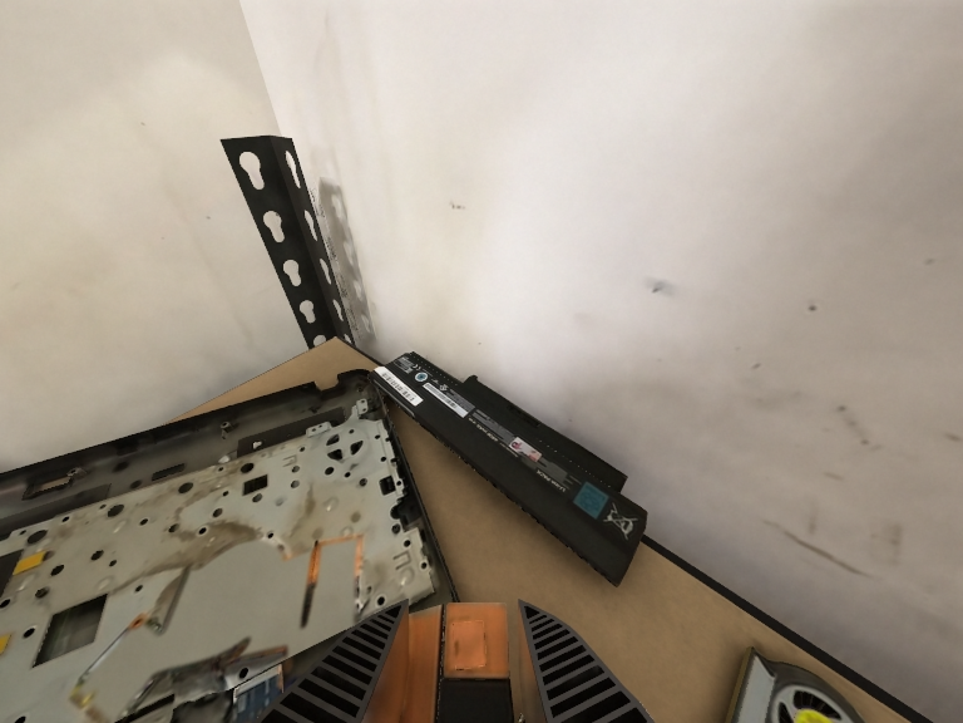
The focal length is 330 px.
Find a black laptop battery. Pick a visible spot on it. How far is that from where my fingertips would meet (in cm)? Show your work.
Where the fingertips would meet: pixel (464, 636), depth ≈ 10.8 cm
Black laptop battery: pixel (454, 411), depth ≈ 22.8 cm
Forward = object depth − fingertip depth = 22.8 − 10.8 = 12.0 cm
Right of the fingertips ≈ -1.3 cm
Down from the fingertips ≈ -5.6 cm
Straight-line distance = √(forward² + right² + down²) = √(12.0² + (-1.3)² + (-5.6)²) = 13.3 cm
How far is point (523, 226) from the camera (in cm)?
17.0
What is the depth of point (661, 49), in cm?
10.6
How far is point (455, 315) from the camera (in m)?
0.244
